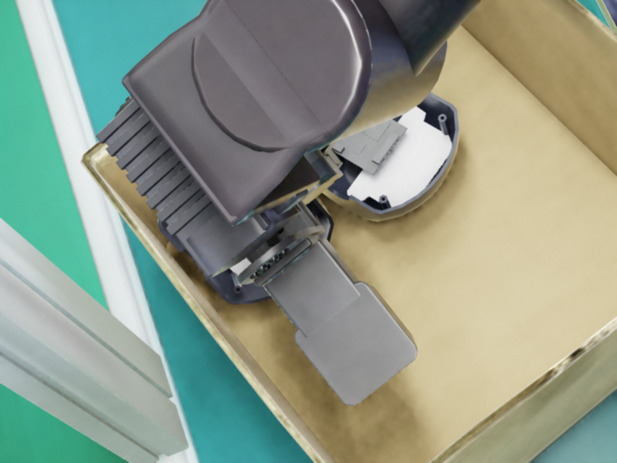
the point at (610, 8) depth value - 153.7 centimetres
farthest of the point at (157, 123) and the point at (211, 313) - the point at (211, 313)
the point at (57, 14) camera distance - 110.3 centimetres
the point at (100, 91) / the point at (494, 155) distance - 29.7 centimetres
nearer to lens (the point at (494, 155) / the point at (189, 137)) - the point at (189, 137)
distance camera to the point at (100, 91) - 107.0 centimetres
